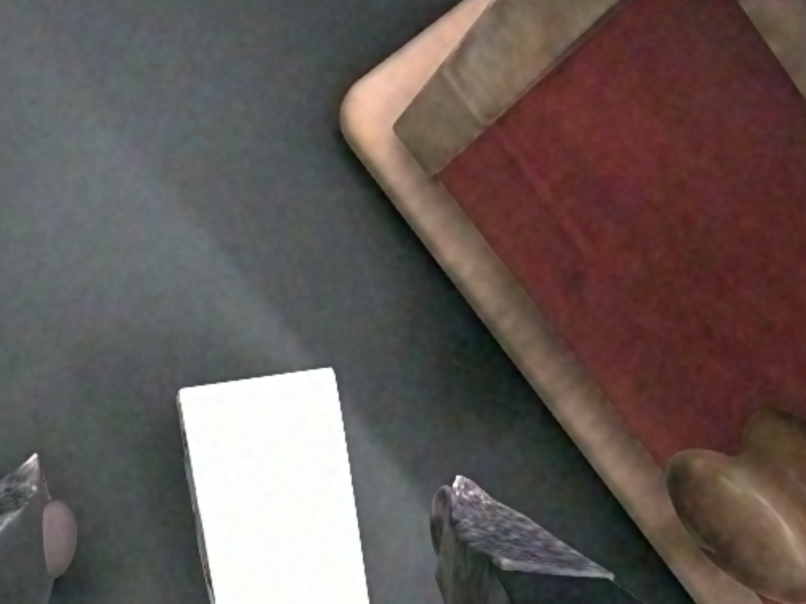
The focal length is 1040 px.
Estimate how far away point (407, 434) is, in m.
0.178
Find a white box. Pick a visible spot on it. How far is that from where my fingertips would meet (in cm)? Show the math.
Where the fingertips would meet: pixel (254, 519), depth ≈ 14.6 cm
White box: pixel (264, 458), depth ≈ 13.9 cm
Forward = object depth − fingertip depth = 13.9 − 14.6 = -0.7 cm
Right of the fingertips ≈ 0.2 cm
Down from the fingertips ≈ -0.9 cm
Distance = √(forward² + right² + down²) = √((-0.7)² + 0.2² + (-0.9)²) = 1.2 cm
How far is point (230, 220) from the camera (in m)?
0.172
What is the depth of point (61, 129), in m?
0.168
